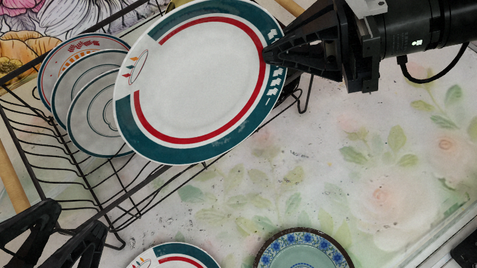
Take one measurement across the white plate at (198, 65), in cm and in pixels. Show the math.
Physical size ≈ 17.6 cm
Edges: (131, 149), (268, 12)
Size in the image = sqrt((268 - 131)^2 + (149 - 12)^2) = 194 px
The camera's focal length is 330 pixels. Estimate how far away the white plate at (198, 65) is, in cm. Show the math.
Distance from the camera = focal length * physical size / size in the image = 330 * 17.6 / 194 = 29.9 cm
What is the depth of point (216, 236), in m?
0.54
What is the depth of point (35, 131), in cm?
65.9
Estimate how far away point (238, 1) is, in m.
0.27
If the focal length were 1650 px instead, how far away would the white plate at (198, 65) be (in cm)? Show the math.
Distance from the camera = focal length * physical size / size in the image = 1650 * 17.6 / 194 = 149.7 cm
